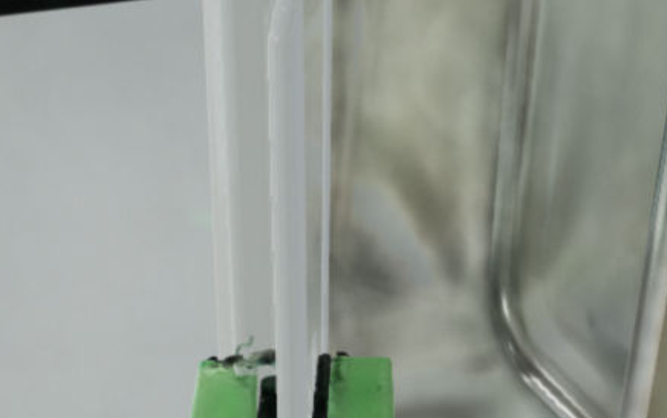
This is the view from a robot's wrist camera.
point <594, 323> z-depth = 28 centimeters
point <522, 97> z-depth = 29 centimeters
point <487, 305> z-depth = 32 centimeters
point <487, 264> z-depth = 31 centimeters
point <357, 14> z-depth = 27 centimeters
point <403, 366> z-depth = 31 centimeters
